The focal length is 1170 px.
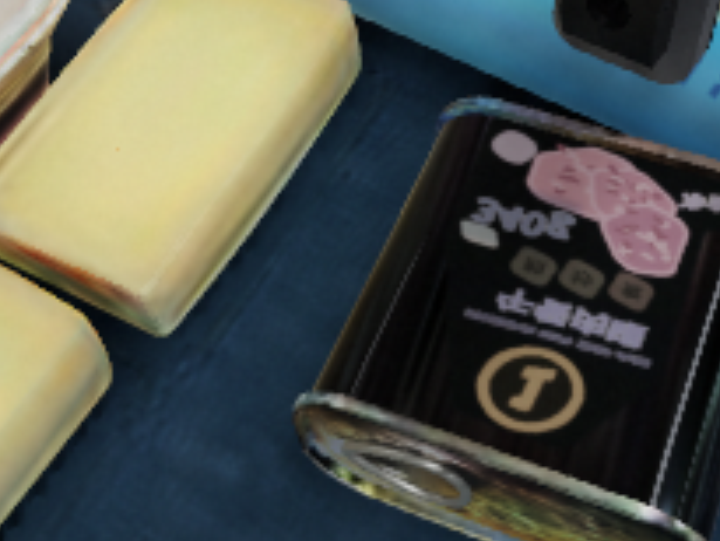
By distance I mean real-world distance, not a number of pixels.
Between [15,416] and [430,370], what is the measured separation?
0.101 m

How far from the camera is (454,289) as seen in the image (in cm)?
27.0

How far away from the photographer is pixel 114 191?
31.2cm

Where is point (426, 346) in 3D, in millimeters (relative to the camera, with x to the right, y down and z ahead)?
(15, 17, 263)

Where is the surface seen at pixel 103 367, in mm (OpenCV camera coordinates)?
(-65, 24, 304)

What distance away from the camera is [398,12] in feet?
1.146

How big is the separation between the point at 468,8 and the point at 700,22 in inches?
7.28

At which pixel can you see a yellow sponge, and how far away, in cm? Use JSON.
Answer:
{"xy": [121, 209], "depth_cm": 30.9}

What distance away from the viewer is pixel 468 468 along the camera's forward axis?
0.258 meters

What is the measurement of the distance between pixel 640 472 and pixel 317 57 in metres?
0.152

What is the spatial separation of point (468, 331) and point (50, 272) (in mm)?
122

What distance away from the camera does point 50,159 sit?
1.051ft

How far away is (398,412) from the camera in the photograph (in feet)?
0.838

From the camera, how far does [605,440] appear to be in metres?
0.248

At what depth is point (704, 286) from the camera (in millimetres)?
264

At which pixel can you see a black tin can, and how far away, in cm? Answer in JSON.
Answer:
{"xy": [623, 384], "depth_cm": 25.4}
